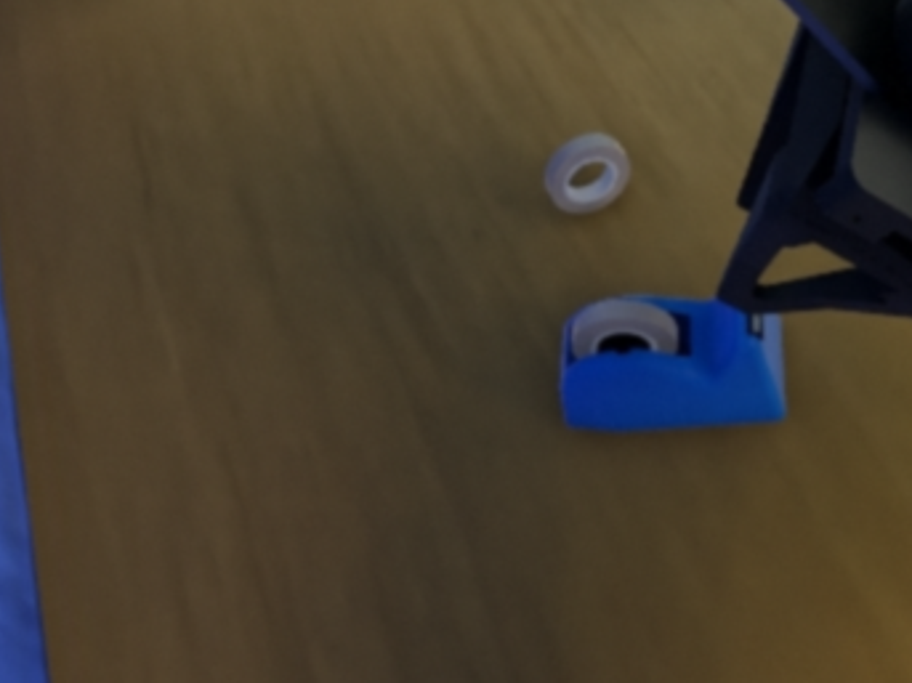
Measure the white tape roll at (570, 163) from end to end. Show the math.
True size ~ 4.3 cm
Endpoints: (550, 191), (624, 154)
Size in the image = sqrt((624 - 550)**2 + (191 - 154)**2) = 83 px
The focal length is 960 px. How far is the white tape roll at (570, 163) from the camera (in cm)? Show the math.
Depth = focal length * true size / size in the image = 960 * 4.3 / 83 = 49.7 cm
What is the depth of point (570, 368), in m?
0.443
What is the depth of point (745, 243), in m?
0.274
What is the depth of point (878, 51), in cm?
22.6
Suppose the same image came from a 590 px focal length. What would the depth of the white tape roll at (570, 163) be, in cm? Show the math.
Depth = focal length * true size / size in the image = 590 * 4.3 / 83 = 30.6 cm
